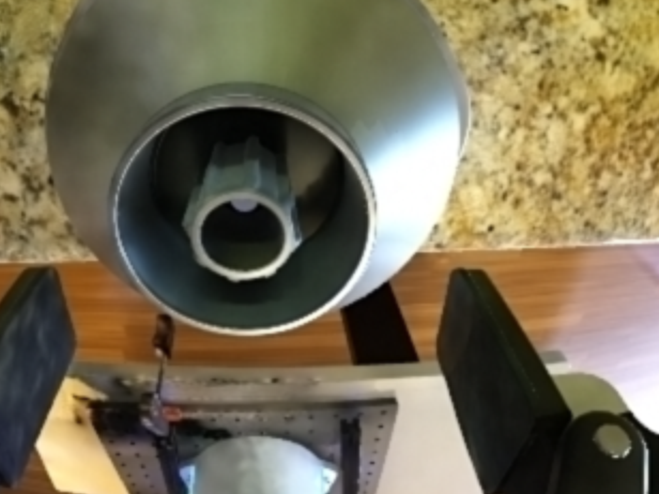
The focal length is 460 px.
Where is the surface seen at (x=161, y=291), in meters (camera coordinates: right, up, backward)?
(-0.038, -0.010, -0.099)

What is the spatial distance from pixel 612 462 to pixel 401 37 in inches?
3.97

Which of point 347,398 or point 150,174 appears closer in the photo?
point 150,174

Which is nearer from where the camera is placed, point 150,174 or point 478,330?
point 478,330

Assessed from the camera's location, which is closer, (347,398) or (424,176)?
(424,176)

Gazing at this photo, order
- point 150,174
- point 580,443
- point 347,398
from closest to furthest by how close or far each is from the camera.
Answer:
point 580,443
point 150,174
point 347,398

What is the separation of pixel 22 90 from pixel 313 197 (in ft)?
0.698

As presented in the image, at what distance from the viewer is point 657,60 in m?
0.247

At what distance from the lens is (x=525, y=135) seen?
267 millimetres

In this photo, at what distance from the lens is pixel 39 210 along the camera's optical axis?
255 mm

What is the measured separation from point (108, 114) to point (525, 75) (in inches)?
9.43

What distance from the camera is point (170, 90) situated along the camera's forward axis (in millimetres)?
85

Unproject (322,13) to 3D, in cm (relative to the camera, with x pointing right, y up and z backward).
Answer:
(-0.1, 5.2, -9.5)

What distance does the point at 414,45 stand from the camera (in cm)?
10.9

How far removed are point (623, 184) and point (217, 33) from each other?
0.319 metres

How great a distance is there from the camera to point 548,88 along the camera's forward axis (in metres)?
0.252

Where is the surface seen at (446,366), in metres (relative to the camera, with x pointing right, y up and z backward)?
(0.023, -0.023, -0.087)

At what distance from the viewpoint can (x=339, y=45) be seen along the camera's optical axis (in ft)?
0.312

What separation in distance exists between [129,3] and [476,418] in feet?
0.382

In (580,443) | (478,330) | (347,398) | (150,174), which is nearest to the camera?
(580,443)

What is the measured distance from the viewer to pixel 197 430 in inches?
17.84

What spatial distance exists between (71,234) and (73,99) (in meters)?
0.196

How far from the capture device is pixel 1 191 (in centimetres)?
24.4
